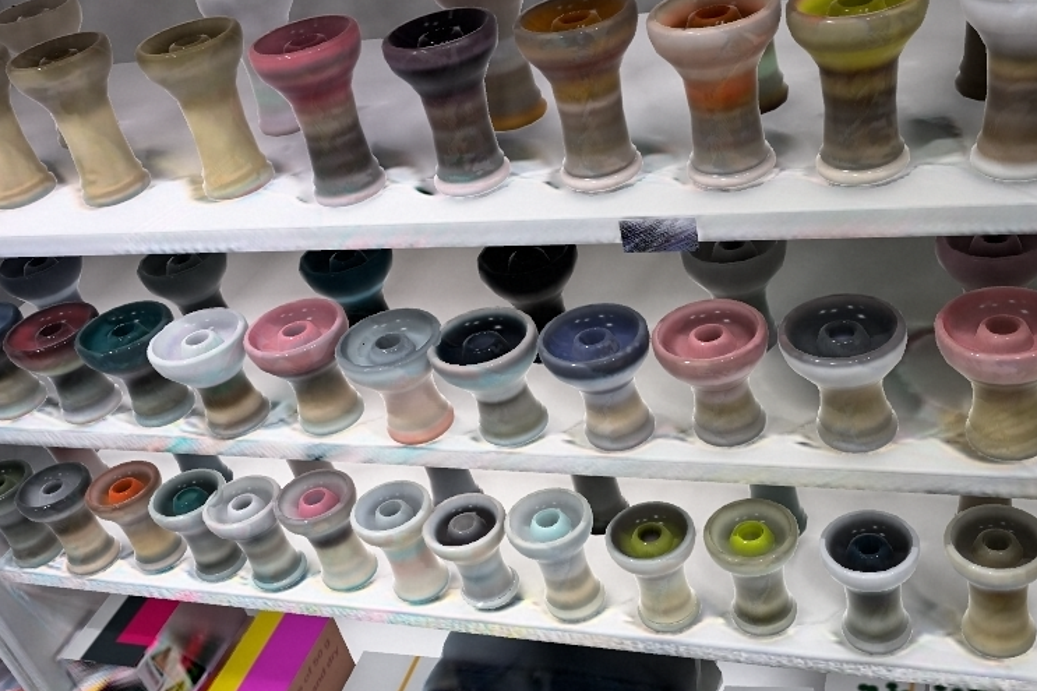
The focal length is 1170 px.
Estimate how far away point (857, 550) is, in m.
0.678
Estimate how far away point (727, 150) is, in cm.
55.4
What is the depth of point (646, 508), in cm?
74.6
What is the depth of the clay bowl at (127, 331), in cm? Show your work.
True size ≈ 8.4 cm
Edges: (117, 307), (151, 428)
Size in the image = sqrt((151 - 117)^2 + (428 - 307)^2) = 126 px
Depth = focal length * true size / size in the image = 1170 * 8.4 / 126 = 78.0 cm
